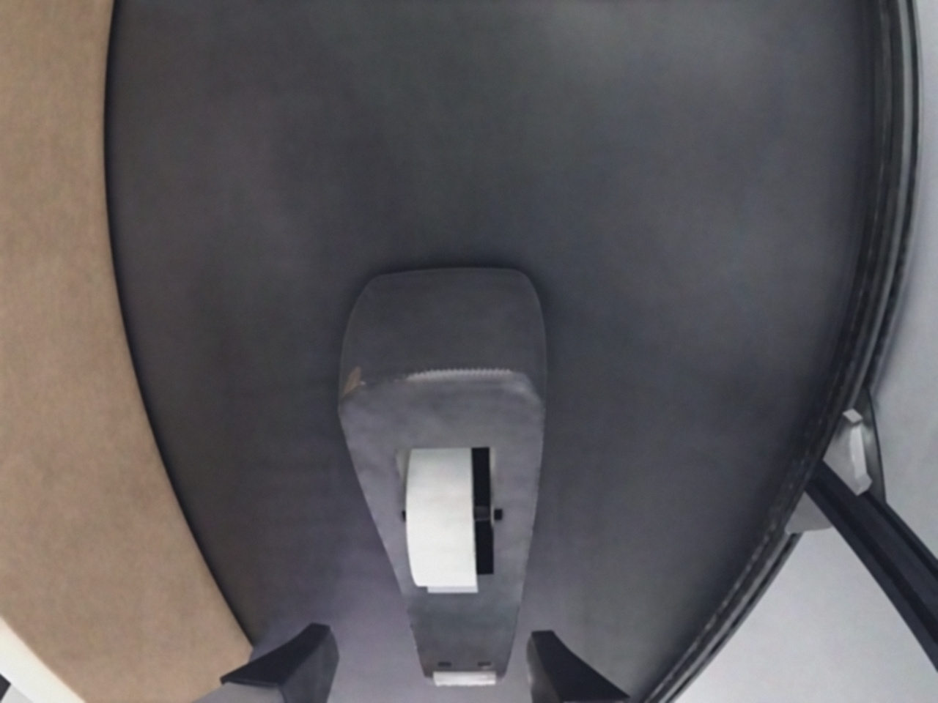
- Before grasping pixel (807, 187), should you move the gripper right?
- Yes.
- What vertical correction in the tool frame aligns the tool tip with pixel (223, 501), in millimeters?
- Down: 28 millimeters.
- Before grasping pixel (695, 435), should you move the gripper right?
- Yes.
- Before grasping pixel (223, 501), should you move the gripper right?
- No.
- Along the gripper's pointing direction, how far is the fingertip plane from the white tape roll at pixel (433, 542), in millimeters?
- 39 millimeters.
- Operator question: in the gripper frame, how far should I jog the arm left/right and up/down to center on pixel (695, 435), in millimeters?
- Right: 111 millimeters and up: 14 millimeters.
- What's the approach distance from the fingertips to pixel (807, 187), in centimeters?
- 7.3 centimeters.
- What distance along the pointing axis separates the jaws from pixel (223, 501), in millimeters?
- 115 millimeters.
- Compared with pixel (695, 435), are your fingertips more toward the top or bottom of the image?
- Bottom.
